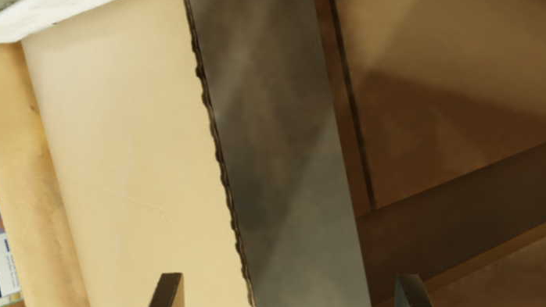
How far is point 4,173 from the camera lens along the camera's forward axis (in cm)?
44.9

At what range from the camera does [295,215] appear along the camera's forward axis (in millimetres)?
183

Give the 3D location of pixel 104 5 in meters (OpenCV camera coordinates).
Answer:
(-0.074, -0.065, 0.309)

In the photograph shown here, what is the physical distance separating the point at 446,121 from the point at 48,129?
0.252 m

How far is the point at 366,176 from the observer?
1.374 ft

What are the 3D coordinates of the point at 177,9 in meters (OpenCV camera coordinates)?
(-0.034, -0.051, 0.251)

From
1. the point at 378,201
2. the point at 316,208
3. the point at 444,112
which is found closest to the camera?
the point at 316,208

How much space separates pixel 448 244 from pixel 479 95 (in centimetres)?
10.3

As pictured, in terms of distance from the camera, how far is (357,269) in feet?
0.653

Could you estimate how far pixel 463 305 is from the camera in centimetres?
38.3

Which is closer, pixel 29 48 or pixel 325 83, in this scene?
pixel 325 83

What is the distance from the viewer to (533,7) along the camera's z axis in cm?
49.0

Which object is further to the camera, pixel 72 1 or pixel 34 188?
pixel 34 188

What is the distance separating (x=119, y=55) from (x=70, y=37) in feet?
0.212

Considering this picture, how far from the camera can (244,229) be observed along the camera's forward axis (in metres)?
0.171

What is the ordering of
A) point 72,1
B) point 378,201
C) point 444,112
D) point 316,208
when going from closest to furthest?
point 316,208 < point 72,1 < point 378,201 < point 444,112

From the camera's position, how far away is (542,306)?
0.361m

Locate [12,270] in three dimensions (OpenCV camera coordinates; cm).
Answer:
(-18.5, 8.3, 50.0)

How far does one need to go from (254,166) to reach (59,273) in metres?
0.333

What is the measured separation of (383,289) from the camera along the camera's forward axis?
44.7 centimetres

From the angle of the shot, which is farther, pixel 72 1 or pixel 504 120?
pixel 504 120

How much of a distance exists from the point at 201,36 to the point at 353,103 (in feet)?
0.839

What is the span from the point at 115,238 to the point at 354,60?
16.9 cm
